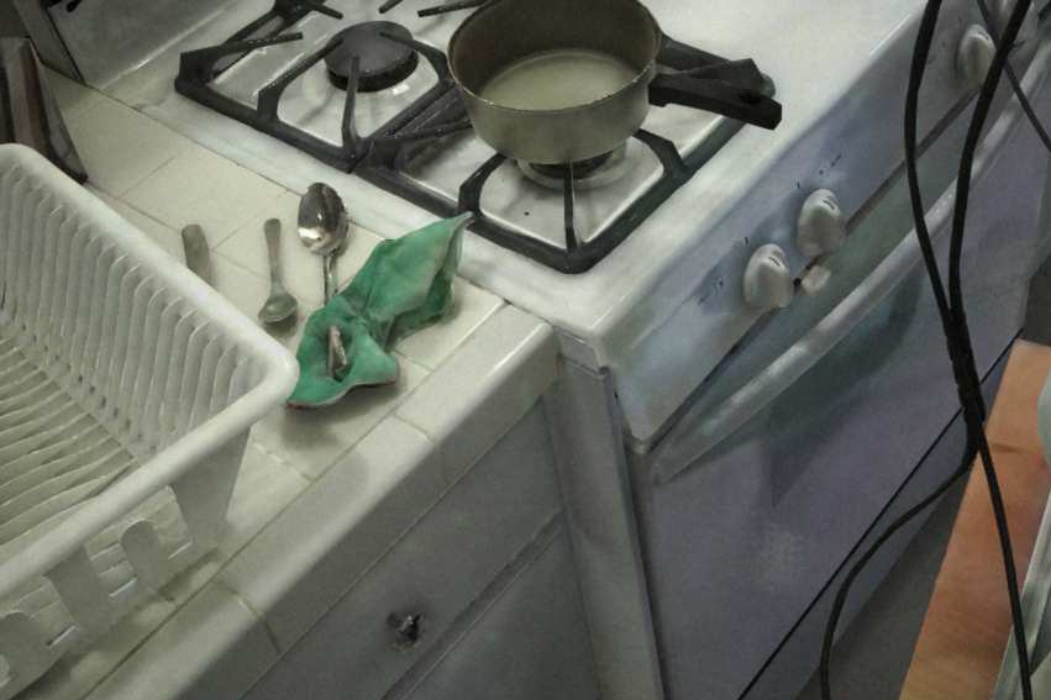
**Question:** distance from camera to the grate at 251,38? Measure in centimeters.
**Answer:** 125.6 centimeters.

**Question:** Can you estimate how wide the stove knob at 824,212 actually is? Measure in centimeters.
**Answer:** 3.8 centimeters.

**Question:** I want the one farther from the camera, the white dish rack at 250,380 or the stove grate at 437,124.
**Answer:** The stove grate.

